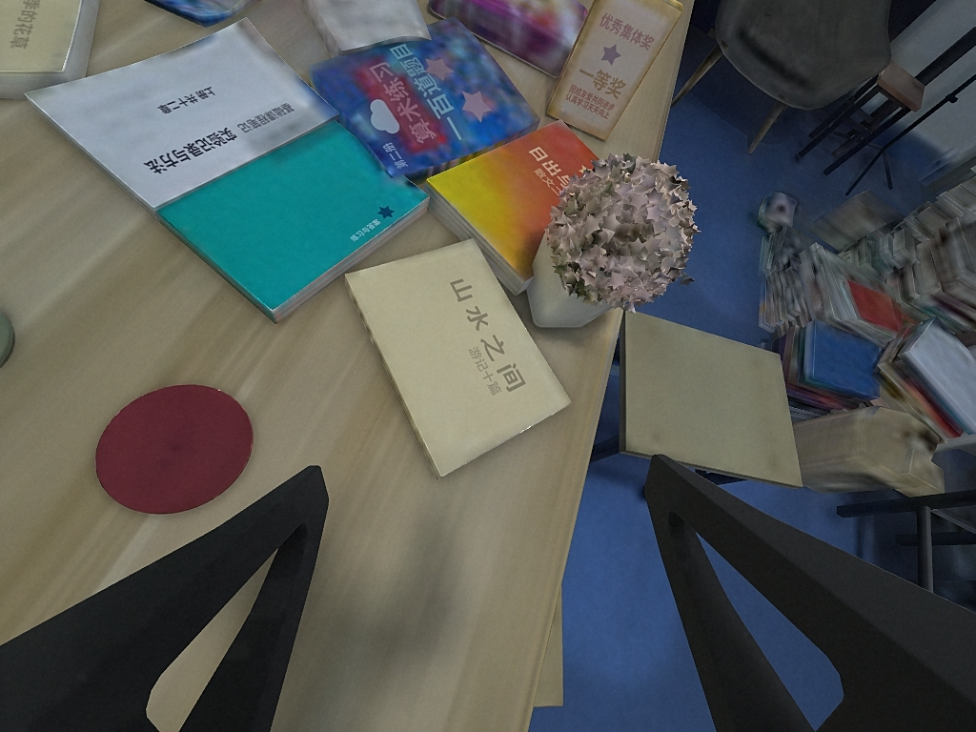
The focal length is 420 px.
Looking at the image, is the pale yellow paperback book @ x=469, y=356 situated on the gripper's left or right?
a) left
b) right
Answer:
a
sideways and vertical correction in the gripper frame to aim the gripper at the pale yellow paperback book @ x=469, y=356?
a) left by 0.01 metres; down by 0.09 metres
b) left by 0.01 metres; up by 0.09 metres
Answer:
a
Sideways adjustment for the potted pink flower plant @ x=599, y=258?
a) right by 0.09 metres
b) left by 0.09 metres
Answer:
a
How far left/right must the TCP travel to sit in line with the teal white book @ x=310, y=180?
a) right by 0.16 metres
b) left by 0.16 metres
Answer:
b
